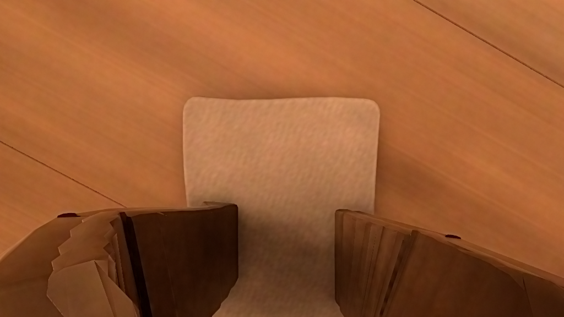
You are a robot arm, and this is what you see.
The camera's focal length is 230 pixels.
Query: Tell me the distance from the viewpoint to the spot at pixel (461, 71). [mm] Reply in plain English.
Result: The spot at pixel (461, 71) sits 116mm from the camera.
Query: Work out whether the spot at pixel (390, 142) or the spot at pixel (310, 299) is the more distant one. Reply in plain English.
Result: Of the spot at pixel (390, 142) and the spot at pixel (310, 299), the one sitting further away is the spot at pixel (390, 142).
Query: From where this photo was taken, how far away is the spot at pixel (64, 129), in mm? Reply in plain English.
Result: The spot at pixel (64, 129) is at a depth of 120mm.
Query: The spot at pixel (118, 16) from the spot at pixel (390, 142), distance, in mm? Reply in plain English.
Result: The segment joining the spot at pixel (118, 16) and the spot at pixel (390, 142) has a length of 148mm.
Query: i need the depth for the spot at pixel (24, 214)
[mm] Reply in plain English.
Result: The spot at pixel (24, 214) lies at roughly 124mm from the camera.
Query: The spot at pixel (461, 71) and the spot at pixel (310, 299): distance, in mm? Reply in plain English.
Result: The direct distance between the spot at pixel (461, 71) and the spot at pixel (310, 299) works out to 128mm.
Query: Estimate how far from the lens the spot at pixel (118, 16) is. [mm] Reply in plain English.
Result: In this image, the depth of the spot at pixel (118, 16) is roughly 114mm.
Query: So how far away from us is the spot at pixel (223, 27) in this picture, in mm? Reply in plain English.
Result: The spot at pixel (223, 27) lies at roughly 114mm from the camera.
